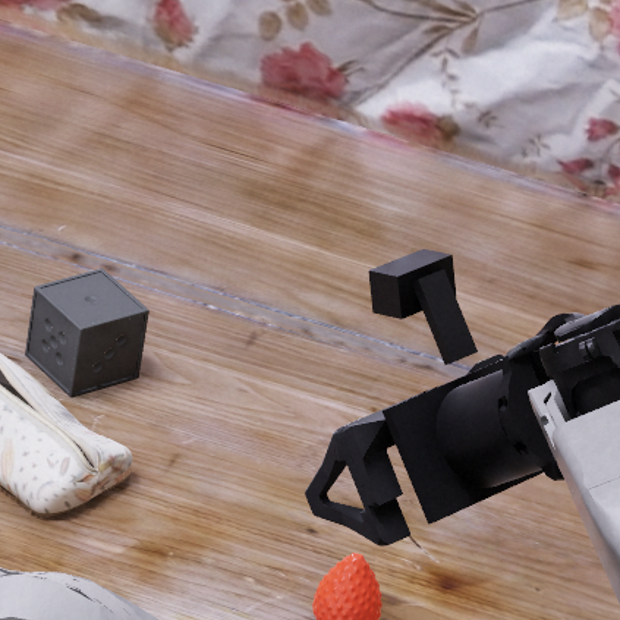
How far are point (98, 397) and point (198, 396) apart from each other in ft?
0.215

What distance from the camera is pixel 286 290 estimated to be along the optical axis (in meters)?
2.847

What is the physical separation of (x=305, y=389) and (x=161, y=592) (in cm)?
25.2

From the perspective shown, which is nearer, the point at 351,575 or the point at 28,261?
the point at 351,575

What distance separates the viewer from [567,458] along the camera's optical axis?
83.16 inches

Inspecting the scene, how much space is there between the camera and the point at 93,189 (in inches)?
114.86

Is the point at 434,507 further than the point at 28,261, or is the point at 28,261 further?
the point at 28,261

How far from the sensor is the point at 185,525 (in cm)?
260.8

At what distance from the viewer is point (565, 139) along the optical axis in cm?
299.9

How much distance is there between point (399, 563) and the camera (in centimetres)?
260.8

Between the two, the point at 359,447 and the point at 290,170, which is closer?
the point at 359,447

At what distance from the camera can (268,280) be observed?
2.854 m

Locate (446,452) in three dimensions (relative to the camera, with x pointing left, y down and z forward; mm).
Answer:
(-72, 76, 2260)

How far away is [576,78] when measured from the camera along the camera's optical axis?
9.747ft

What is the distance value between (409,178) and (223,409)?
1.118ft

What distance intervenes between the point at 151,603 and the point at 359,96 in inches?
24.31

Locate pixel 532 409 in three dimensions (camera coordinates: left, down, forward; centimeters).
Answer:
(-11.6, 5.2, 222.0)
